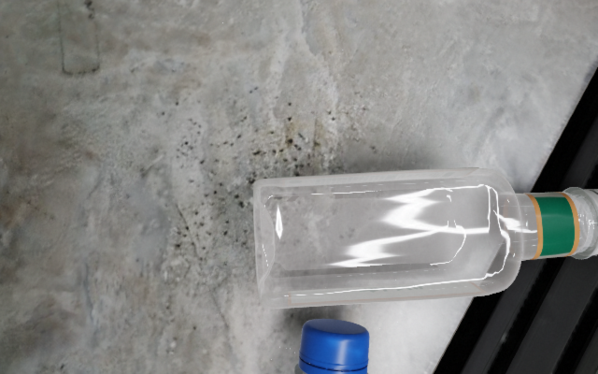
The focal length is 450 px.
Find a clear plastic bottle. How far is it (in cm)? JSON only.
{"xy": [330, 236], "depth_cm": 18.0}
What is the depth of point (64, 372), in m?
0.22
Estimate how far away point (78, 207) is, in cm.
22.7
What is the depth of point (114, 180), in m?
0.23
